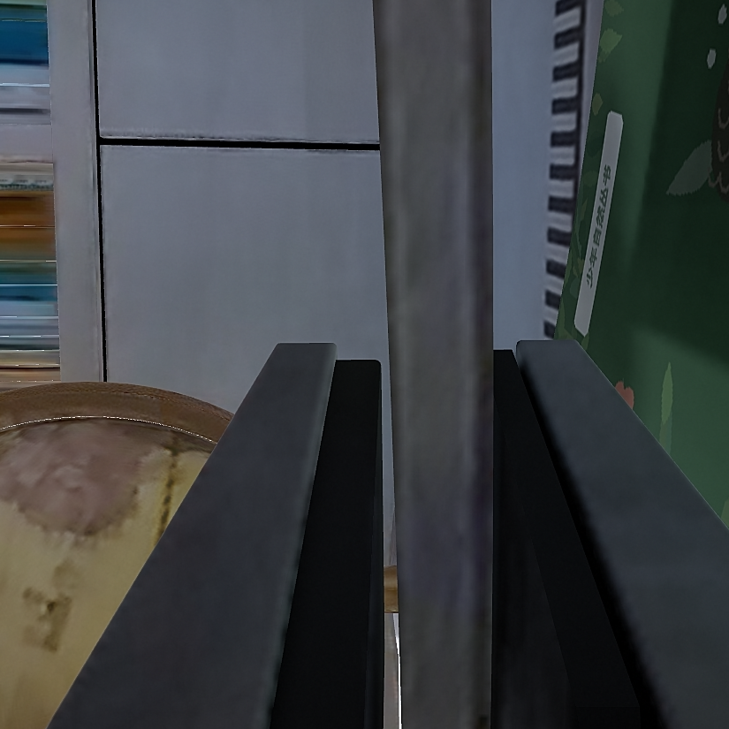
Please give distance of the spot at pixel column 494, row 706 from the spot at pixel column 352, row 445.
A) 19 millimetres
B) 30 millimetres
A) 19 millimetres
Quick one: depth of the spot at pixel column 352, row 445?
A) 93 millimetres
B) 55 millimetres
B) 55 millimetres
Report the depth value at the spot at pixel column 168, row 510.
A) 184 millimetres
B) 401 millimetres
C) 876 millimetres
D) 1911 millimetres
B) 401 millimetres
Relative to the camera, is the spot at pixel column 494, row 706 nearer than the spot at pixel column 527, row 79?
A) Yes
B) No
A) Yes
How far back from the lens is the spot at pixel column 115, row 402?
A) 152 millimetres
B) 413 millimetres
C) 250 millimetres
B) 413 millimetres
